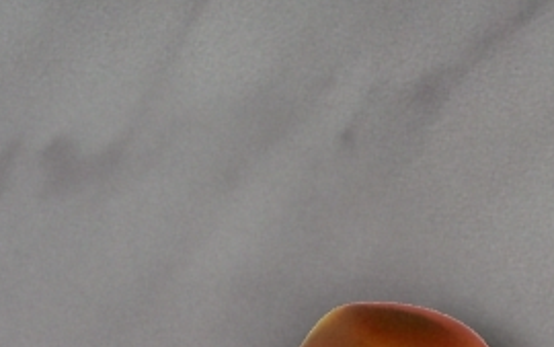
Query: Is pixel <392, 13> at less than 30 cm from the camera? Reply YES or NO.
Result: YES
Query: what is distance of pixel <74, 220> to the camera
I need it in centimetres. Roughly is fine. Reply in plain English.
Result: The camera is separated from pixel <74, 220> by 20 cm.
Query: Work out how far pixel <216, 204> is from the camera's viewpoint. I need it in centimetres. Roughly is fine. Reply in plain English.
Result: Relative to the camera, pixel <216, 204> sits at a depth of 20 cm.
Query: depth of pixel <438, 173>
I need it in centimetres. Roughly is fine. Reply in plain English.
Result: The z-distance from the camera to pixel <438, 173> is 19 cm.
